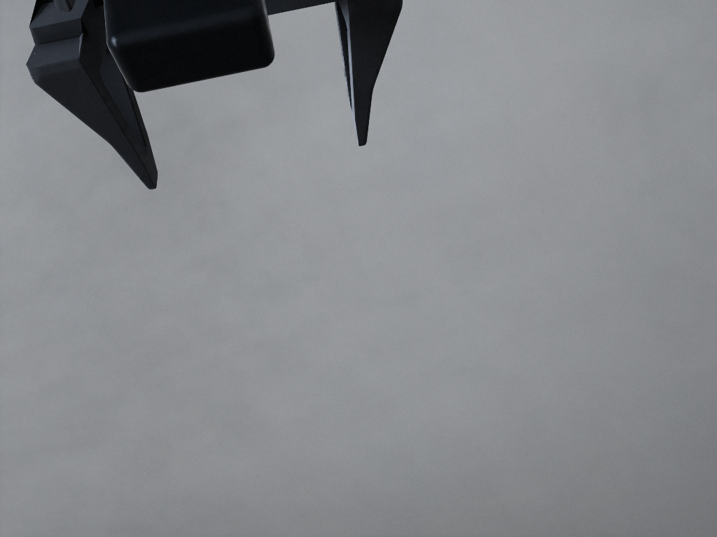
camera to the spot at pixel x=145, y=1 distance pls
about 21.5 centimeters
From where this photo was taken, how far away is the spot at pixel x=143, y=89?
about 22.7 centimeters
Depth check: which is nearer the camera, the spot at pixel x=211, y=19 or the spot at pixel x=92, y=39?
the spot at pixel x=211, y=19
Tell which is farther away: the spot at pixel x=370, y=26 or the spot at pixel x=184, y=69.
the spot at pixel x=370, y=26
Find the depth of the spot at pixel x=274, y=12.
about 28.8 centimeters
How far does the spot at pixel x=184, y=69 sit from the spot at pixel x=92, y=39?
about 10.8 centimeters
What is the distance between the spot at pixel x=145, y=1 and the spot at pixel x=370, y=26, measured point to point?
about 10.5 centimeters
